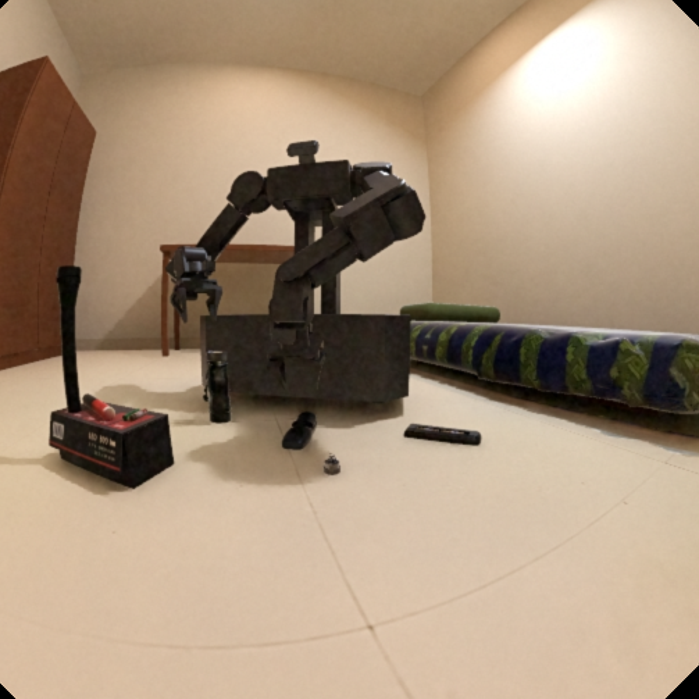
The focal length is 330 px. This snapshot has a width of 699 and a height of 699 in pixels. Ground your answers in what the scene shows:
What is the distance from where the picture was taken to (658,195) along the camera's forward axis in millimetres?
1021

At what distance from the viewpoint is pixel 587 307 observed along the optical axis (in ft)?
5.182

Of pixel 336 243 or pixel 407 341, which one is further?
pixel 407 341

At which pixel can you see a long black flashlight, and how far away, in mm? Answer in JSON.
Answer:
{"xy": [67, 277], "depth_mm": 389}

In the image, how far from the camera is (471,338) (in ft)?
3.778

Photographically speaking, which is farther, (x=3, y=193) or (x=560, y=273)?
(x=560, y=273)

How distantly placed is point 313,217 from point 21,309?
1.854 metres

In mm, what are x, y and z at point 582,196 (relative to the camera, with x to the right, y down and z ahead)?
(1410, -909, 1492)

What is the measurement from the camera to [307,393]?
0.816 m

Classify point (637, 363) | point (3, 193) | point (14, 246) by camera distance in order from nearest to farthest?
point (637, 363)
point (3, 193)
point (14, 246)

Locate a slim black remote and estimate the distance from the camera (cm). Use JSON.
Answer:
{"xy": [437, 431], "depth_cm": 64.6}

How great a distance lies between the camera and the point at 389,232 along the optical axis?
0.611 meters

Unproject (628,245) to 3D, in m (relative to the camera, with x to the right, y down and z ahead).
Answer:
(1.497, -0.548, 1.260)

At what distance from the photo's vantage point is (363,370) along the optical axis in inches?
31.08

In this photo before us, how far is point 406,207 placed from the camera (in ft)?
1.941

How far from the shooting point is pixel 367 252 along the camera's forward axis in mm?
611

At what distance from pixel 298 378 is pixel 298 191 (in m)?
0.559

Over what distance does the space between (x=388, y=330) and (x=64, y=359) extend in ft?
2.229

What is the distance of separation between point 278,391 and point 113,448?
0.486 meters
